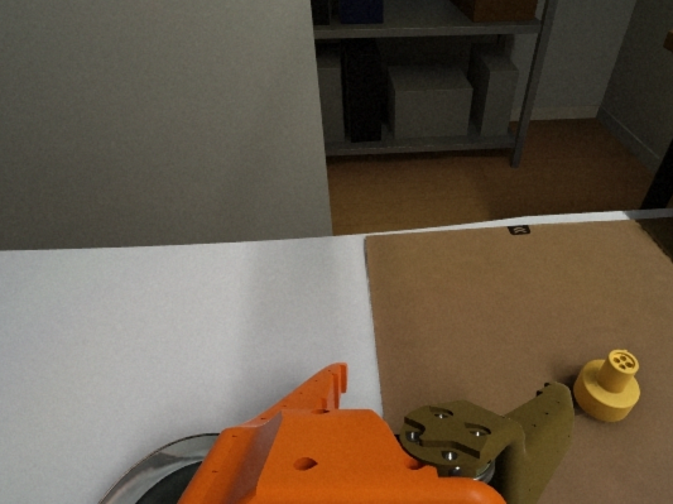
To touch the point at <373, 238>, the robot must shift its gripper 6 millimeters to the left, 35 millimeters up and 123 millimeters forward.
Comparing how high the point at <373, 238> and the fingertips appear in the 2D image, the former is higher.
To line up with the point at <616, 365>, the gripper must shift right.
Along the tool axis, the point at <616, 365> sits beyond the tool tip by 8 millimeters.
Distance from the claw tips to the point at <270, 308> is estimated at 99 millimeters.
